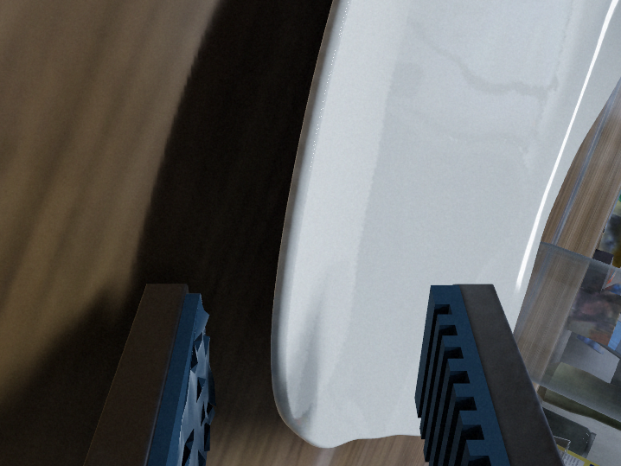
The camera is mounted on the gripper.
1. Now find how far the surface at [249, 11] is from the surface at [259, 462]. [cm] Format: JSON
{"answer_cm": 11.3}
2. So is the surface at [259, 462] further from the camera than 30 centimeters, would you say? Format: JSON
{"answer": false}
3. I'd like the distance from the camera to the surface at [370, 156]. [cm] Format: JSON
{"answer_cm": 12.5}
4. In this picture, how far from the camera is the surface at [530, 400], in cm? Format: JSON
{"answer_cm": 7.7}
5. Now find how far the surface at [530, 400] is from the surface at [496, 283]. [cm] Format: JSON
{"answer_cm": 17.6}
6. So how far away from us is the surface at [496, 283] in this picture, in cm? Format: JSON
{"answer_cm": 24.8}
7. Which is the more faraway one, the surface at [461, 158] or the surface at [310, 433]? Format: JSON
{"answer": "surface at [461, 158]"}
